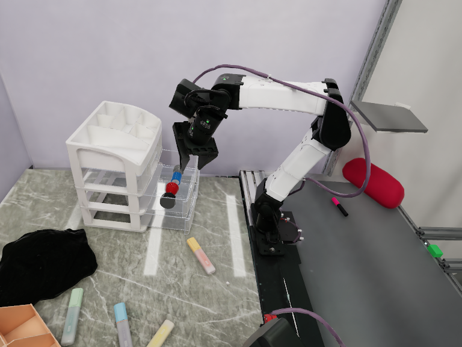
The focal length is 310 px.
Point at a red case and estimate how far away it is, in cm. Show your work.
Location: (379, 179)
Opposite edges: (373, 199), (391, 175)
Size in pixels = sqrt((391 - 373)^2 + (199 - 175)^2) = 30 px
True size: about 10.3 cm
Depth = focal length * true size / size in pixels = 310 * 10.3 / 30 = 106.4 cm
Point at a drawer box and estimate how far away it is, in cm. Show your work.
Location: (120, 140)
Opposite edges: (69, 160), (199, 175)
Size in pixels = sqrt((199 - 69)^2 + (175 - 160)^2) = 131 px
True size: about 33.9 cm
Depth = focal length * true size / size in pixels = 310 * 33.9 / 131 = 80.2 cm
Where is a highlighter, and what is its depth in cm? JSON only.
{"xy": [125, 330], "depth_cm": 62.1}
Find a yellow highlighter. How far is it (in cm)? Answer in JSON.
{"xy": [157, 338], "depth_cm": 61.6}
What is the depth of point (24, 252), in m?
0.72
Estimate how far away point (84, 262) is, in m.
0.73
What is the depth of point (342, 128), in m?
0.63
